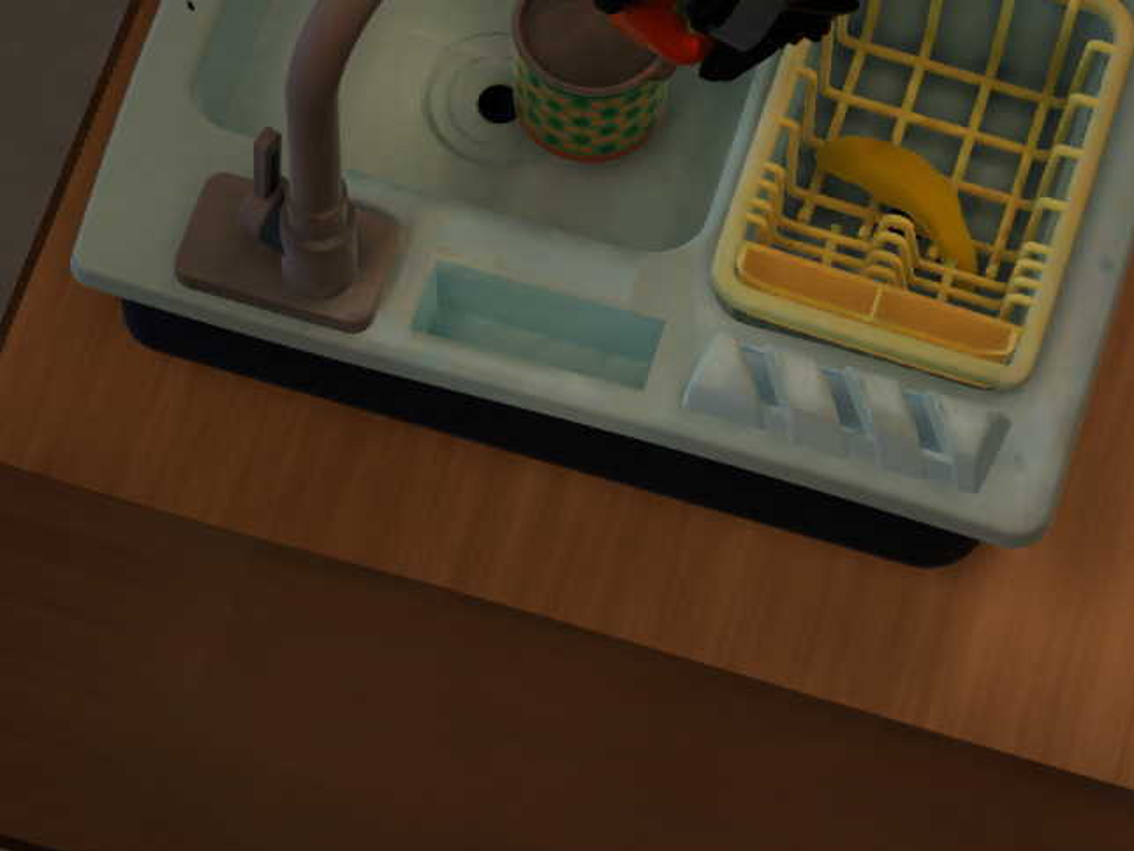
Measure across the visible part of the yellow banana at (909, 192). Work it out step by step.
Actual span ≈ 6.8 cm
Edge pixels: (840, 137), (973, 243)
Span in pixels = √((973 - 840)² + (243 - 137)²) = 170 px
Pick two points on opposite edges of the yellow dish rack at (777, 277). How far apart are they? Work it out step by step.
Actual span ≈ 13.2 cm
Edge pixels: (764, 104), (1086, 206)
Span in pixels = √((1086 - 764)² + (206 - 104)²) = 338 px
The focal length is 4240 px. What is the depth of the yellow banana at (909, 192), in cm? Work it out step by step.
Distance = focal length × actual span / span in pixels = 4240 × 6.8 / 170 = 169.6 cm
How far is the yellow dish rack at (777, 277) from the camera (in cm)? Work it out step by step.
Distance = focal length × actual span / span in pixels = 4240 × 13.2 / 338 = 165.6 cm
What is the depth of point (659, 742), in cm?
153.7
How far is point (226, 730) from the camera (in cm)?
152.8
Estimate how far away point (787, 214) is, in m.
1.705
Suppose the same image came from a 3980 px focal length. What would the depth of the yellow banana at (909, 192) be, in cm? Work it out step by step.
Distance = focal length × actual span / span in pixels = 3980 × 6.8 / 170 = 159.2 cm
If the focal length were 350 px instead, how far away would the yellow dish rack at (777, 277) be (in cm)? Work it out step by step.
Distance = focal length × actual span / span in pixels = 350 × 13.2 / 338 = 13.7 cm
